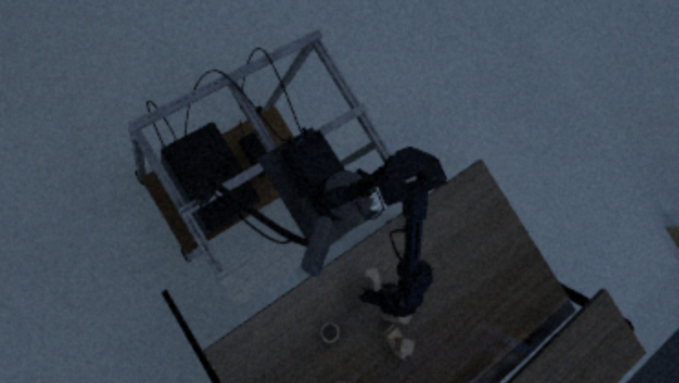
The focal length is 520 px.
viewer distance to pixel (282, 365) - 1.10 m
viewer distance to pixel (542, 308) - 1.33 m
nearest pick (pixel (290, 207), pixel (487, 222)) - Pixel (290, 207)
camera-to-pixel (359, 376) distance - 1.15 m
